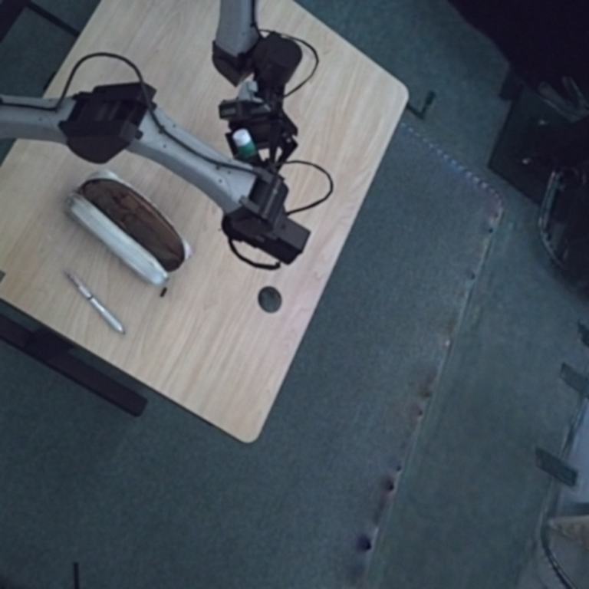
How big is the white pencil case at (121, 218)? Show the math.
Physical size ≈ 21.2 cm
Endpoints: (80, 184), (179, 267)
Size in the image = √((179 − 80)² + (267 − 184)²) = 129 px
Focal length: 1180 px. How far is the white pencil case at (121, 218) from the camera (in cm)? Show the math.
Distance from the camera = focal length × physical size ÷ size in the image = 1180 × 21.2 ÷ 129 = 193.9 cm
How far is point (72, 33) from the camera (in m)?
2.696
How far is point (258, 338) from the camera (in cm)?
208.2
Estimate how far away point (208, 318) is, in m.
2.043
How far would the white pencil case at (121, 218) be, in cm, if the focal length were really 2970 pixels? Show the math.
Distance from the camera = focal length × physical size ÷ size in the image = 2970 × 21.2 ÷ 129 = 488.1 cm
